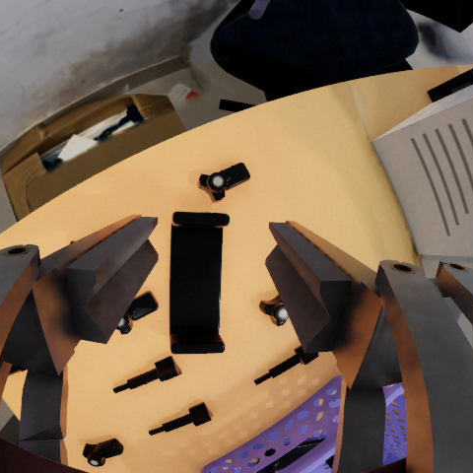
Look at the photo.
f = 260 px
Per the wrist feed, pointing the jaws at the black phone clip at pixel [191, 276] needs a move down.
The arm's lateral step to align the jaws with the black phone clip at pixel [191, 276] is 1.3 cm to the left.
To center on the point at [421, 166], the arm must translate right.
Relative to the gripper, the point at [196, 313] is on the left.
The in-plane displacement between the gripper axis and the point at [208, 213] amounts to 0.3 cm to the left and 0.8 cm up.
Looking through the wrist camera, the vertical separation between the gripper's forward line and the point at [421, 166] is 4.3 cm up.
In my own camera frame, to point at the point at [196, 313] I have to go down.
